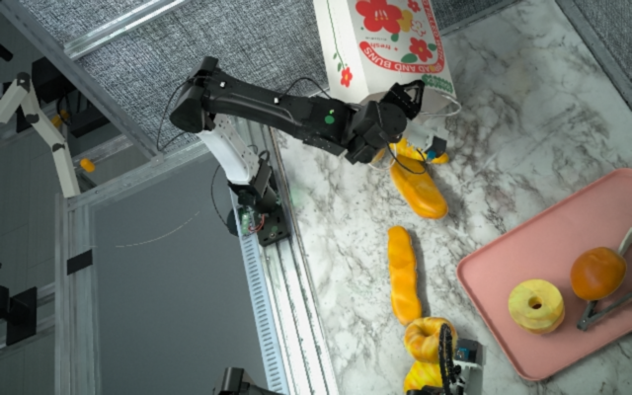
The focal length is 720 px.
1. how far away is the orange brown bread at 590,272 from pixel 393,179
Around 0.43 m
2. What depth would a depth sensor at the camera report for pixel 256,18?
Around 1.61 m
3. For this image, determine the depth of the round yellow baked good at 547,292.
Around 1.22 m
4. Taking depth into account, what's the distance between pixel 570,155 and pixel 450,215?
Around 0.26 m
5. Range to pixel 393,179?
Around 1.46 m
